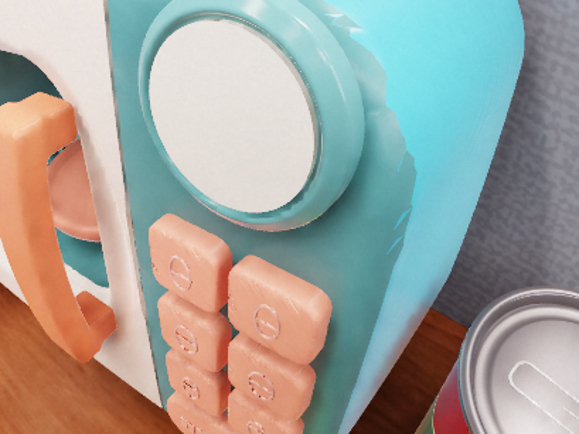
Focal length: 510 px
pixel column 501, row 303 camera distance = 4.9 in
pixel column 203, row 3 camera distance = 2.6 in
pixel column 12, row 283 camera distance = 7.6 in
